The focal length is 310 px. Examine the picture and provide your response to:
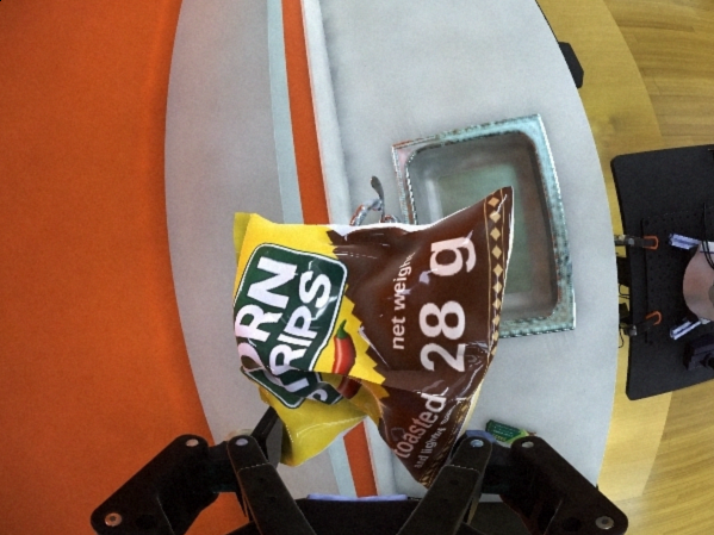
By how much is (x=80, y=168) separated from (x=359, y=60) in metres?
0.74

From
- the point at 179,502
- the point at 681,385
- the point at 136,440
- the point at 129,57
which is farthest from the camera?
the point at 681,385

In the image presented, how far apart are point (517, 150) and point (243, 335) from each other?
77.9cm

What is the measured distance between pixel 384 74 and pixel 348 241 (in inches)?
29.69

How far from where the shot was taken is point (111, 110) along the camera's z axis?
248 millimetres

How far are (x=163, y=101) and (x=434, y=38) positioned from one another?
657 millimetres

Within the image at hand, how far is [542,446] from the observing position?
0.273 feet

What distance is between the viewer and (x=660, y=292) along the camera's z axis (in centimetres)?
45.9

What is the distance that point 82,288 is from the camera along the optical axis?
0.724ft

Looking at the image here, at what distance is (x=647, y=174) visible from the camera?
453 mm

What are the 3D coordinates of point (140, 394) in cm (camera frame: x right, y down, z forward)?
(-23.4, 13.6, 25.8)

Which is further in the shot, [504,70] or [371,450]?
[371,450]

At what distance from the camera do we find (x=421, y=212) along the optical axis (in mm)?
746

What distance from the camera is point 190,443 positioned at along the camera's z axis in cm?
8.8

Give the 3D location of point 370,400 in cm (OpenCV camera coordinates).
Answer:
(0.5, 4.8, 10.4)

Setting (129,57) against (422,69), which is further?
(422,69)

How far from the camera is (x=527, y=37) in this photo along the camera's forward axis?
0.53 metres

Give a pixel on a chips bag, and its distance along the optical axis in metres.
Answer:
[340,313], 0.110 metres
